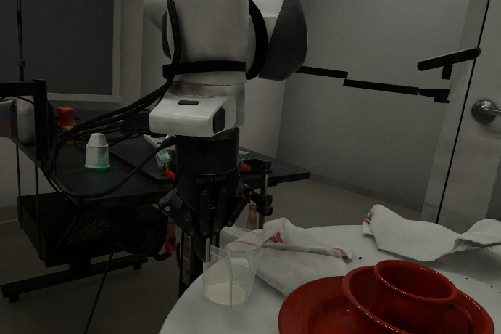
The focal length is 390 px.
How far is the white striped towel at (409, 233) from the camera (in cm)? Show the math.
Physical size ≈ 26.0 cm
Edges: (362, 228), (498, 245)
Size in pixels = √((498 - 362)² + (245 - 228)²) = 137 px
Depth = focal length · physical size / size in pixels = 390 · 26.0 / 137 = 74.0 cm
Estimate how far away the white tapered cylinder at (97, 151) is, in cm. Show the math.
Physical size ≈ 8.2 cm
Edges: (97, 133), (97, 170)
Size in pixels = 170 - 133 = 37 px
Depth = focal length · physical size / size in pixels = 390 · 8.2 / 37 = 86.4 cm
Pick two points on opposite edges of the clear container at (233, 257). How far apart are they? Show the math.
Physical size ≈ 11.0 cm
Edges: (218, 303), (244, 228)
Size in pixels = √((244 - 218)² + (303 - 228)²) = 79 px
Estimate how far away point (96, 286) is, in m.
1.83
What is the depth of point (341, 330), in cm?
48.1
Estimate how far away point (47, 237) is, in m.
1.27
